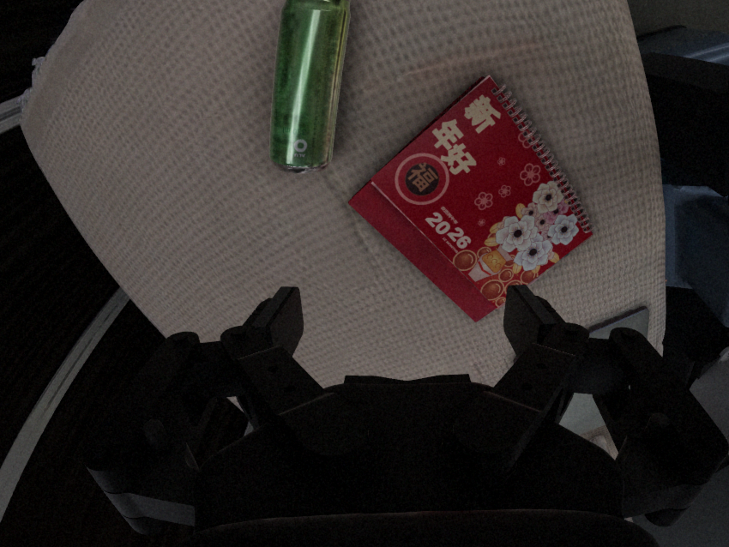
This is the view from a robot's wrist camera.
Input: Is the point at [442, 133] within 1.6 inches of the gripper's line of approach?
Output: no
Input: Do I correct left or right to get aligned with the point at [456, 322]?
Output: right
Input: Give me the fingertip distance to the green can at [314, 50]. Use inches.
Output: 7.6 inches
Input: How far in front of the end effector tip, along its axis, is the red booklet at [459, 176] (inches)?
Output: 7.2 inches
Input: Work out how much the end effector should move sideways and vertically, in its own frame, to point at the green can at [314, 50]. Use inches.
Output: 2.5 inches left / 5.4 inches up
